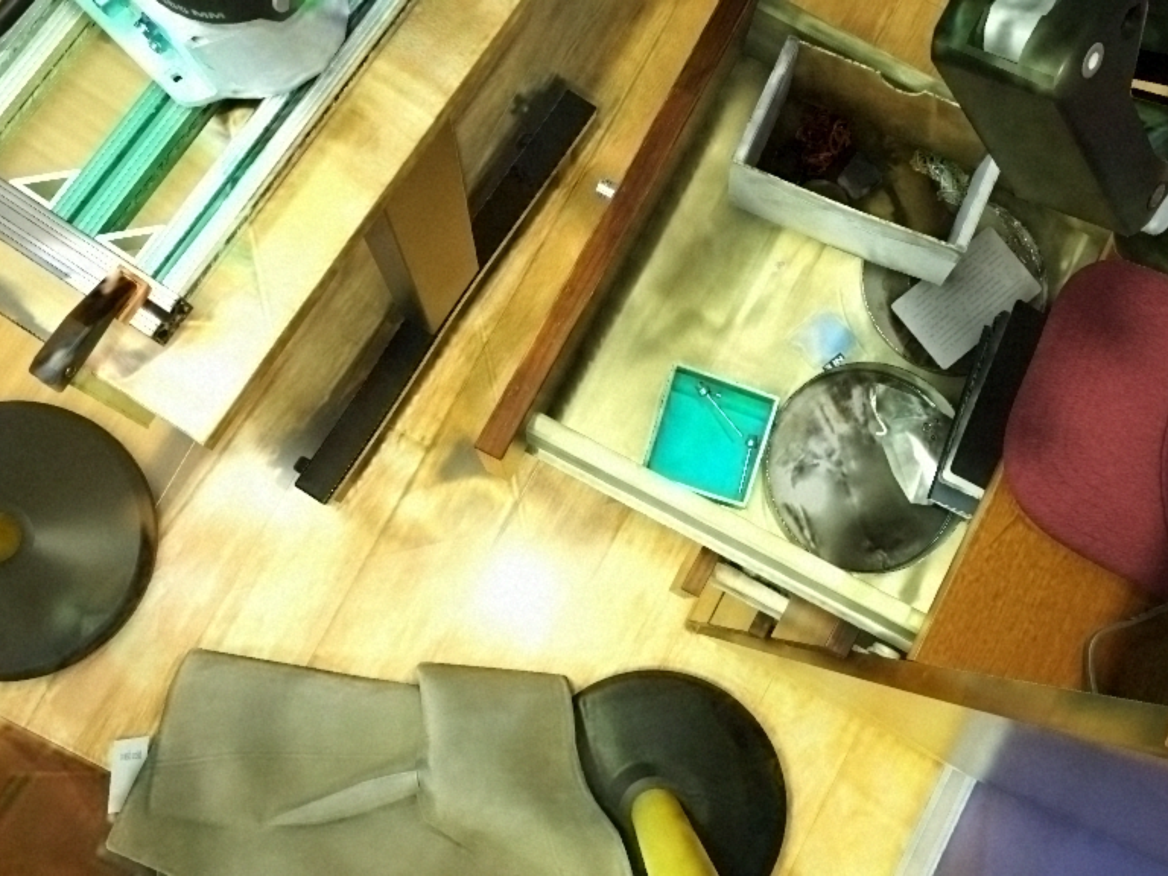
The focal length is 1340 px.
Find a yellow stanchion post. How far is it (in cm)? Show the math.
Pixel: (72, 566)
Endpoints: (38, 401), (38, 677)
Apparent span = 677 - 401 = 276 px
Actual span ~ 35.1 cm
Distance from the camera = focal length * actual span / apparent span = 1340 * 35.1 / 276 = 170.4 cm
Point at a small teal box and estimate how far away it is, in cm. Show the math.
Pixel: (682, 428)
Endpoints: (657, 420), (762, 453)
Apparent span = sqrt((762 - 657)**2 + (453 - 420)**2) = 110 px
Actual span ~ 6.8 cm
Distance from the camera = focal length * actual span / apparent span = 1340 * 6.8 / 110 = 82.8 cm
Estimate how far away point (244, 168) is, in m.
1.03
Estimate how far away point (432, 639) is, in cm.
175.6
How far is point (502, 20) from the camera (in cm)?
110.0
